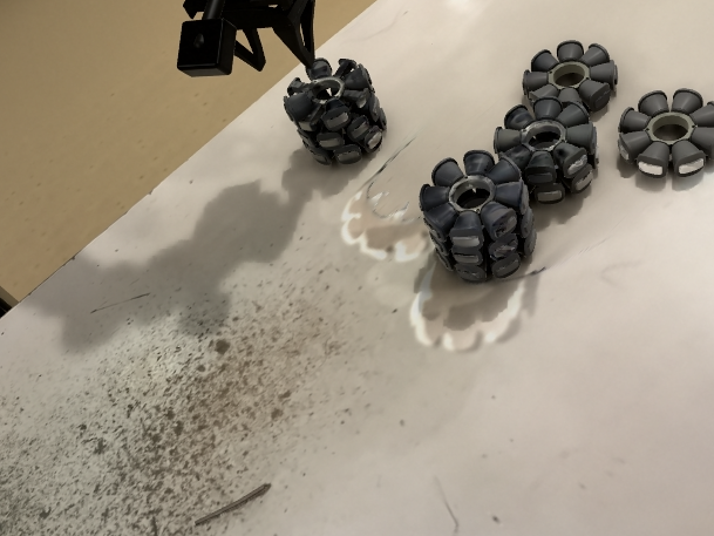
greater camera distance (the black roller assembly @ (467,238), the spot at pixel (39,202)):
The spot at pixel (39,202)
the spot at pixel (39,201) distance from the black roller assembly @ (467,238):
6.5 feet
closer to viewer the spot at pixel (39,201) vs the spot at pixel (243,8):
The spot at pixel (243,8)
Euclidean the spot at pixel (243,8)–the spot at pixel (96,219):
5.4 feet
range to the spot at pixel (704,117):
2.3 feet
